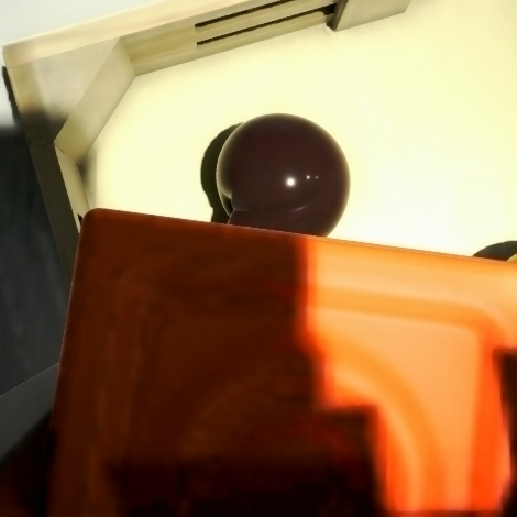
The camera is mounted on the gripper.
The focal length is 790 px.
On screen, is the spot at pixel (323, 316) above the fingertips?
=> yes
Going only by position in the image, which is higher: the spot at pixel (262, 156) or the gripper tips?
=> the spot at pixel (262, 156)
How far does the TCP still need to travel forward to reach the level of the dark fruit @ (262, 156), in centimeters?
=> 16.9
